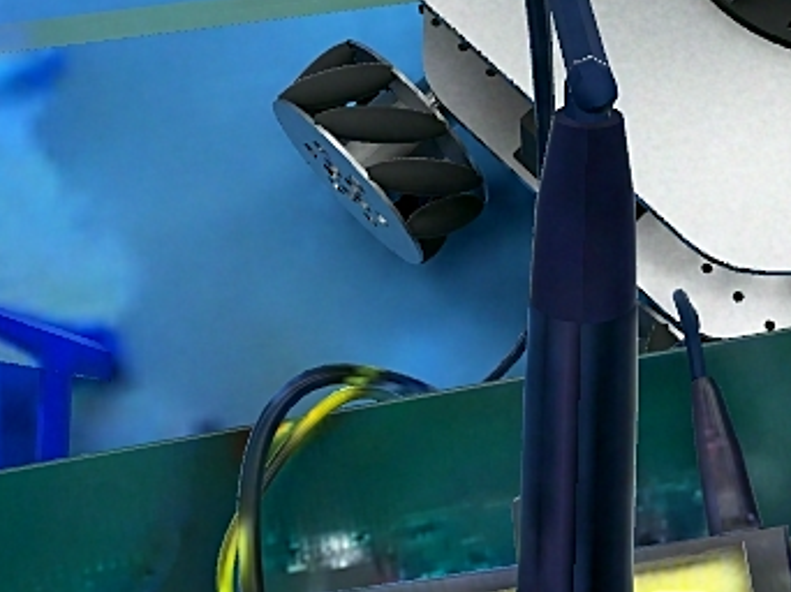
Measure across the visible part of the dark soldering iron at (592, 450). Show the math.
True size ~ 1.2 cm
Endpoints: (522, 449), (635, 451)
Size in pixels = sqrt((635 - 522)**2 + (451 - 449)**2) = 113 px
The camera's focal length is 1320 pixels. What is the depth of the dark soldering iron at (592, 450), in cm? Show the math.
Depth = focal length * true size / size in pixels = 1320 * 1.2 / 113 = 14.0 cm
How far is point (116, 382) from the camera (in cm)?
113.9
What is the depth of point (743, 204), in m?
0.845
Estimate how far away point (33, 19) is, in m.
1.253
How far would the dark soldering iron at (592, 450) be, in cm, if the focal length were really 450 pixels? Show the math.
Depth = focal length * true size / size in pixels = 450 * 1.2 / 113 = 4.8 cm
